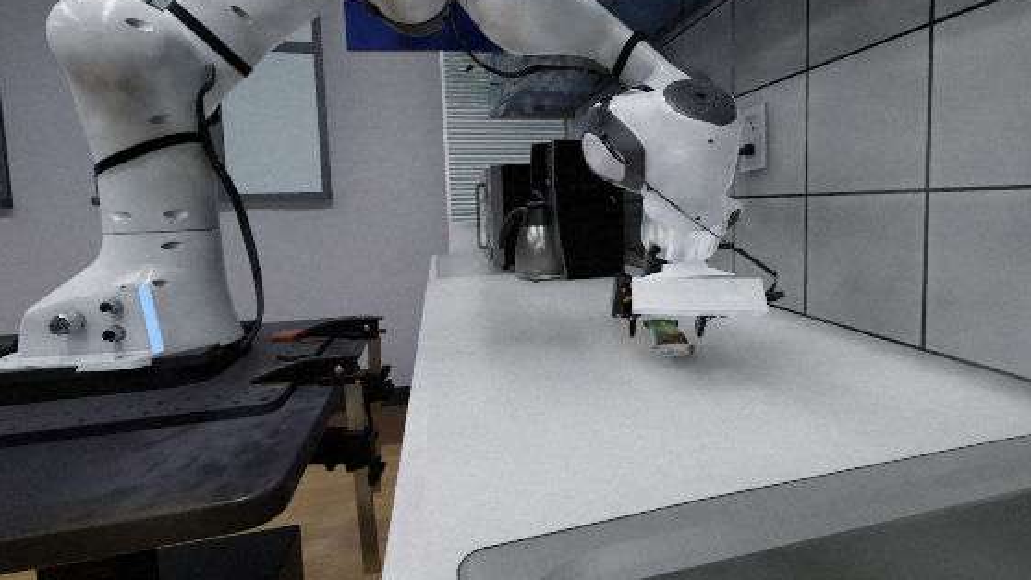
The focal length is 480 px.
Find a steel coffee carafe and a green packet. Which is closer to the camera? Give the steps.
Steel coffee carafe: at (540, 259), depth ≈ 126.4 cm
Green packet: at (667, 329), depth ≈ 66.1 cm
Compare the depths: 66.1 < 126.4
Answer: green packet
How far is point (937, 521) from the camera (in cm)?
30.4
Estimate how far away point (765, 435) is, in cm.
40.7
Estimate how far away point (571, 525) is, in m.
0.30
